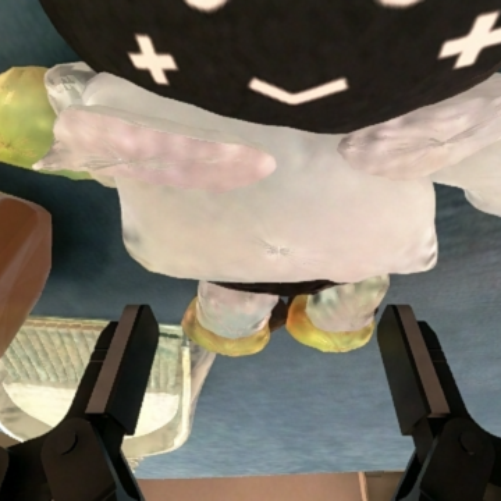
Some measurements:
- The surface at x=270, y=416 — how far ahead of the fingertips along the approach axis?
- 1.3 inches
- What left-right shift would put the TCP in line with the surface at x=270, y=416?
- right 0.1 inches
